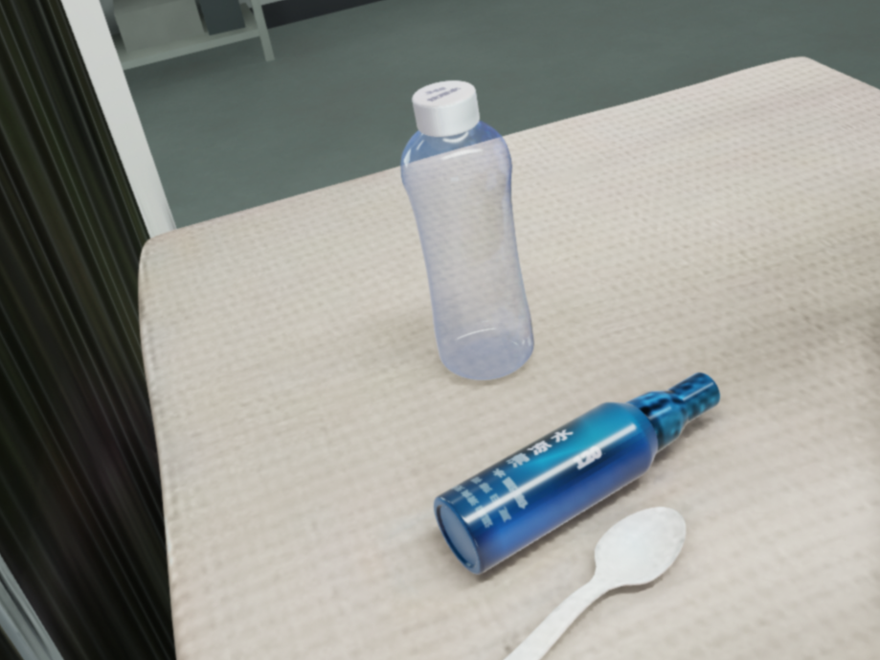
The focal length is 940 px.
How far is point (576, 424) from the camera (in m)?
0.439
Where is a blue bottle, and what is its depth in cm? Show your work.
Location: (485, 524)
Edge pixels: (446, 542), (651, 424)
Apparent size = √((651 - 446)² + (542 - 424)²) = 237 px
Physical size ≈ 11.0 cm
Depth = focal length × physical size / apparent size = 940 × 11.0 / 237 = 43.6 cm
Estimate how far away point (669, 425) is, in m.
0.449
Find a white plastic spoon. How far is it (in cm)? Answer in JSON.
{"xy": [634, 558], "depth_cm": 42.0}
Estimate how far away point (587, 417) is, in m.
0.443
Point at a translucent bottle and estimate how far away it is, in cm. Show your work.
Location: (474, 237)
Edge pixels: (424, 260), (516, 245)
Apparent size = √((516 - 424)² + (260 - 245)²) = 93 px
Physical size ≈ 5.0 cm
Depth = focal length × physical size / apparent size = 940 × 5.0 / 93 = 50.5 cm
